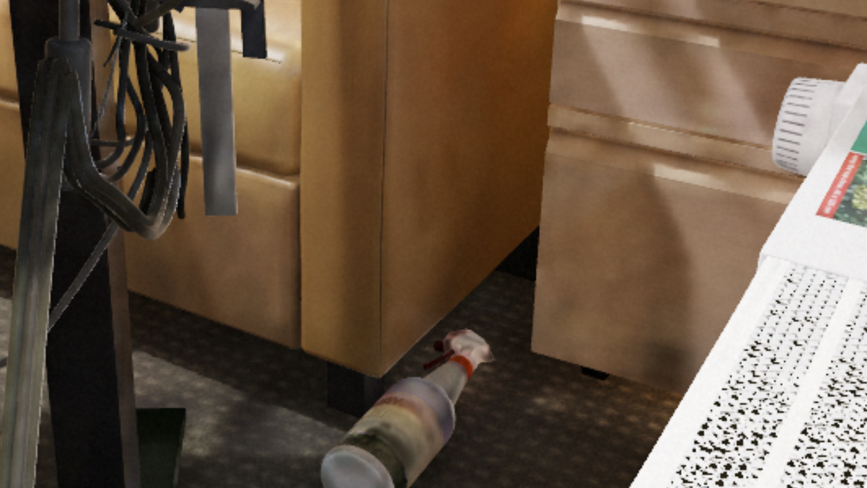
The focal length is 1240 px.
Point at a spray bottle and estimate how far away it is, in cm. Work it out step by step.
Pixel: (380, 444)
Edges: (383, 396), (439, 450)
Apparent span = √((439 - 383)² + (450 - 396)²) = 78 px
Physical span ≈ 8.3 cm
Depth = focal length · physical span / apparent span = 1240 · 8.3 / 78 = 131.9 cm
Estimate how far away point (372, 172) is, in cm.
122.4
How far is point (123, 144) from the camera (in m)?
0.748
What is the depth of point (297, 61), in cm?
125.1
